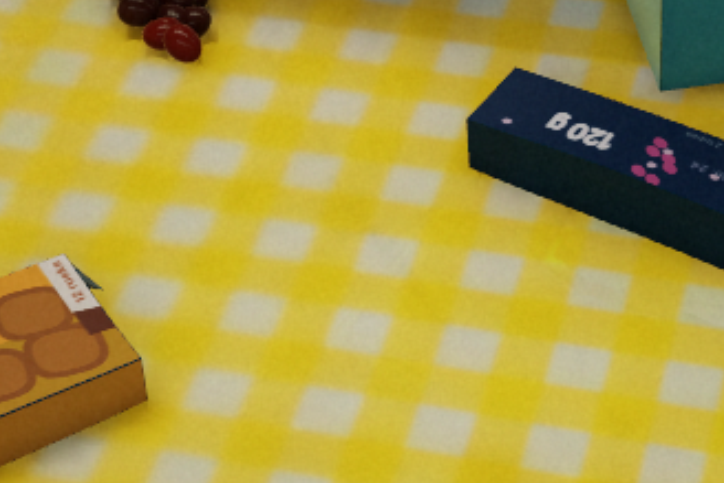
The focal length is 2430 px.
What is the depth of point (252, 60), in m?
1.354
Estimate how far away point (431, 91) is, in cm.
133.0
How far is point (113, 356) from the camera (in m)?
1.142
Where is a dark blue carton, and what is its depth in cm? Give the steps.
Pixel: (575, 142)
Endpoints: (601, 220), (645, 110)
Span in the image = √((645 − 601)² + (220 − 110)²) = 118 px
Physical span ≈ 6.1 cm
Depth = focal length × physical span ÷ span in the image = 2430 × 6.1 ÷ 118 = 125.6 cm
